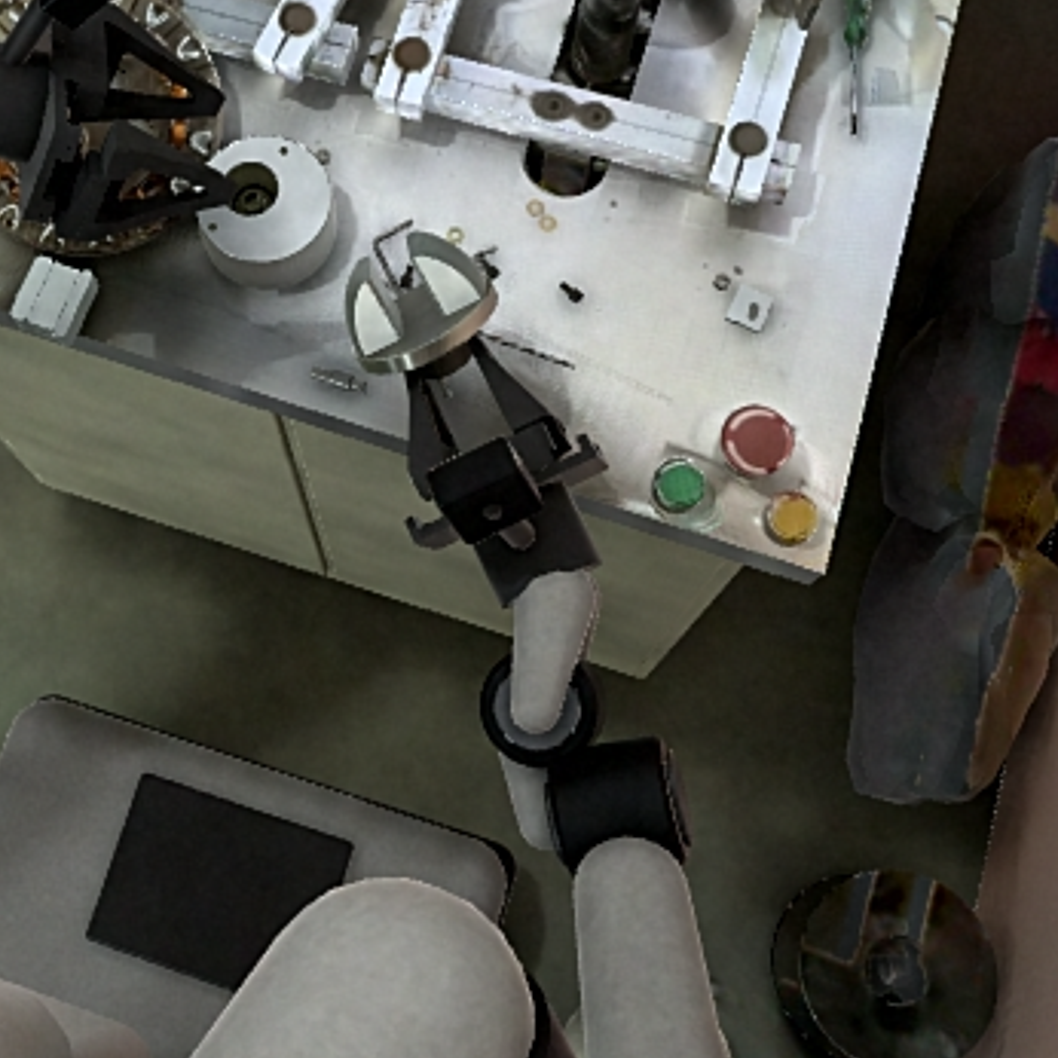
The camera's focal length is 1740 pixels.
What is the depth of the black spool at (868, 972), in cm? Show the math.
Physical span ≈ 21.3 cm
Edges: (771, 972), (996, 972)
Span in the image = 996 - 771 = 225 px
Distance = focal length × physical span / span in the image = 1740 × 21.3 / 225 = 164.7 cm
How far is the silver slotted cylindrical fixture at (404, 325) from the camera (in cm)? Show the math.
Physical span ≈ 7.6 cm
Edges: (380, 375), (447, 241)
Span in the image = √((447 - 380)² + (375 - 241)²) = 150 px
Distance = focal length × physical span / span in the image = 1740 × 7.6 / 150 = 88.2 cm
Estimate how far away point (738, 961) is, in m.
1.662
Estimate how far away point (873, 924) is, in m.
1.536
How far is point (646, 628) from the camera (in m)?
1.414
